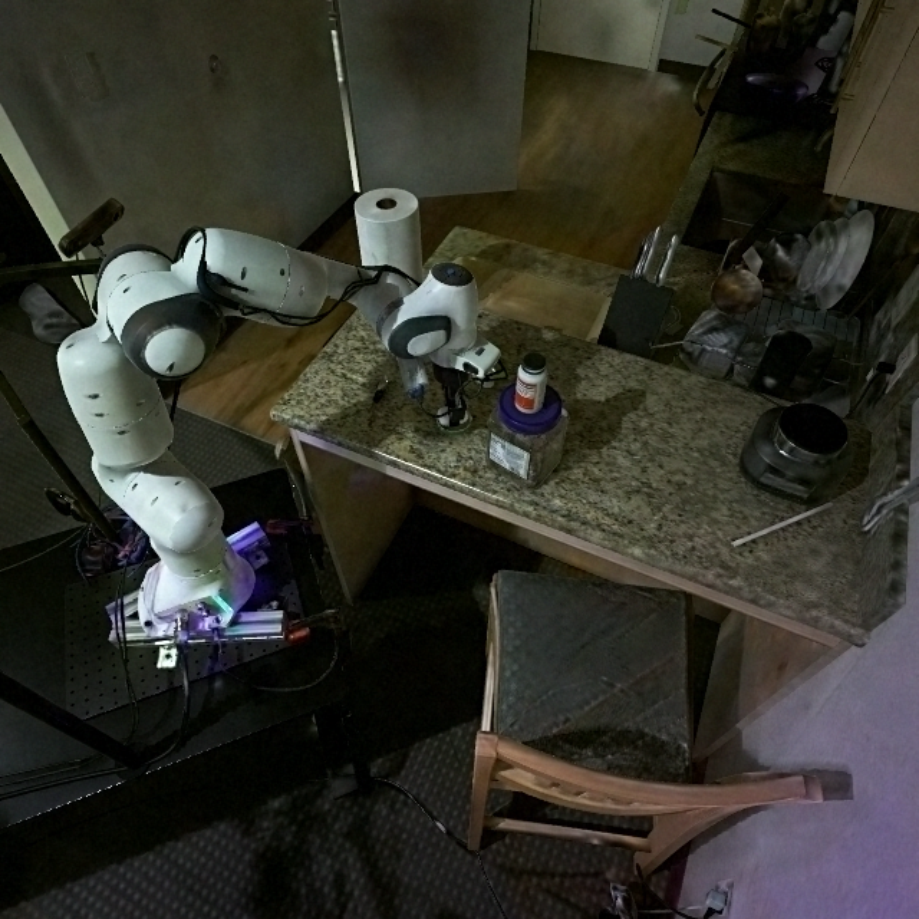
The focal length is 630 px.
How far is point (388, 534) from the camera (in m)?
2.21
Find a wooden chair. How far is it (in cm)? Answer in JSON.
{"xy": [618, 689], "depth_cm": 131.0}
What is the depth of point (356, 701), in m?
1.93
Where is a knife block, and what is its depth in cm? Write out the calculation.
Position in the image: (636, 312)
Edge pixels: (609, 307), (664, 326)
Apparent size = sqrt((664 - 609)^2 + (326 - 307)^2) = 58 px
Real size ≈ 13.5 cm
Distance = focal length * real size / apparent size = 630 * 13.5 / 58 = 146.6 cm
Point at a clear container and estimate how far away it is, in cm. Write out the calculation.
Position in the image: (543, 451)
Edge pixels: (487, 446), (562, 449)
Apparent size = sqrt((562 - 487)^2 + (449 - 446)^2) = 75 px
Real size ≈ 14.5 cm
Distance = focal length * real size / apparent size = 630 * 14.5 / 75 = 121.8 cm
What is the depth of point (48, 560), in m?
1.39
